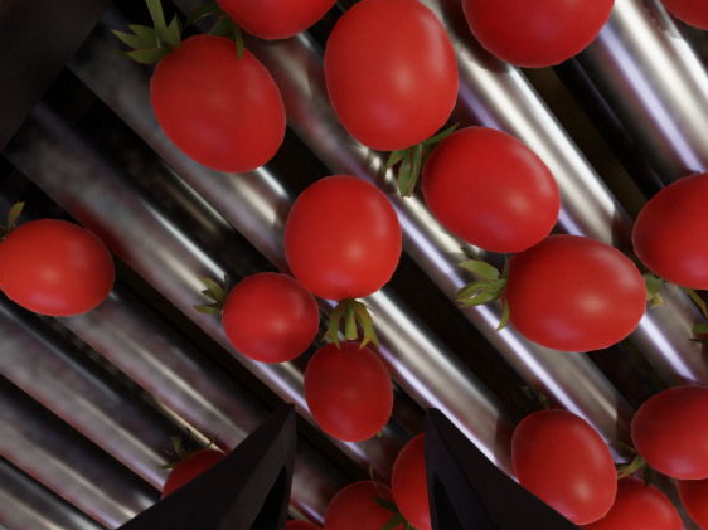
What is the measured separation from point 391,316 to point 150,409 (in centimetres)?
9.6

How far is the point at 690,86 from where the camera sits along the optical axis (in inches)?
3.76

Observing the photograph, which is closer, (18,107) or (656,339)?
(18,107)

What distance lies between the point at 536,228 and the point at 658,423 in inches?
2.97

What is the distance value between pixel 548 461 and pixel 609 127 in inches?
4.98

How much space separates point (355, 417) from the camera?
4.20 inches

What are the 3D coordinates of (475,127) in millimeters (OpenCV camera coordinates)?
(27, -31, 94)

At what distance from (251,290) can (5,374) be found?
9.4cm

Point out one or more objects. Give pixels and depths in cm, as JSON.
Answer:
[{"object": "cherry tomato", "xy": [357, 388], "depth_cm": 10.5}]

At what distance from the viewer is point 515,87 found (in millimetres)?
97

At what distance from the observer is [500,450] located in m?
0.134

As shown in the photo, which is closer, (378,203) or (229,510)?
(229,510)

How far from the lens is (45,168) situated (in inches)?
4.18

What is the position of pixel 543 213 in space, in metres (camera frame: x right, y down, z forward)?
(0.039, -0.011, 0.087)

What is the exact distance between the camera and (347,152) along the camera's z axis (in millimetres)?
103

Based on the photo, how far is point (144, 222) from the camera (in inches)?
4.46

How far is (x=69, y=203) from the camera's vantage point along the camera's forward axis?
0.110 metres

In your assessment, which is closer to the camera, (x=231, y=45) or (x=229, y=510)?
(x=229, y=510)
